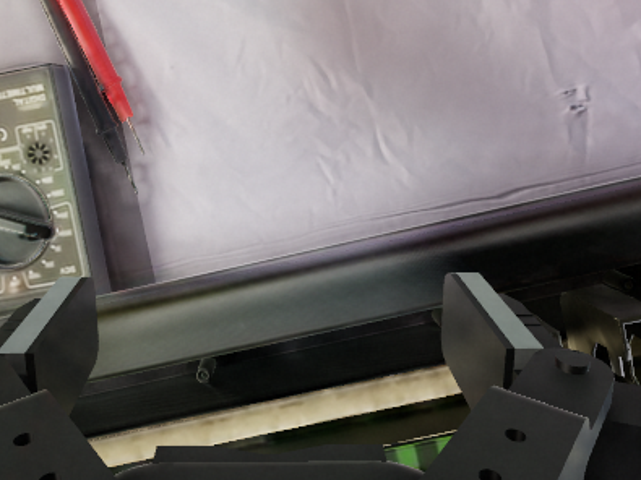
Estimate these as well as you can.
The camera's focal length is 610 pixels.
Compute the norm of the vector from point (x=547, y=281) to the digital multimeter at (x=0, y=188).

21.0 cm

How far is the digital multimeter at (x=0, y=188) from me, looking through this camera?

23.5 cm

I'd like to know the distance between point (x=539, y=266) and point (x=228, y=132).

13.0 cm

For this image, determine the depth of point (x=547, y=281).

22.8 cm

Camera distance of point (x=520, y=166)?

26.4 cm

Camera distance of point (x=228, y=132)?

25.3 cm

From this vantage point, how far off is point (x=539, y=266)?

22.7 cm

